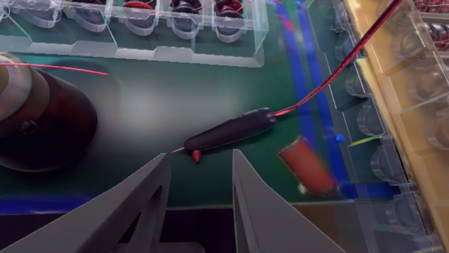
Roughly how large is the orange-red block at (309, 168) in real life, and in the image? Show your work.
Physical size ≈ 7.2 cm
Endpoints: (290, 144), (330, 193)
Size in pixels = √((330 − 290)² + (193 − 144)²) = 63 px
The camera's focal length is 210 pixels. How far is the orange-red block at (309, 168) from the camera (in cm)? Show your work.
Depth = focal length × physical size ÷ size in pixels = 210 × 7.2 ÷ 63 = 24.0 cm
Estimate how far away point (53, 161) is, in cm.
19.7
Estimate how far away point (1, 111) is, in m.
0.147
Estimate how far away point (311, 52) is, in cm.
31.4
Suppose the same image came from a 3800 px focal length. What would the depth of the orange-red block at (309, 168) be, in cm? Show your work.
Depth = focal length × physical size ÷ size in pixels = 3800 × 7.2 ÷ 63 = 434.3 cm
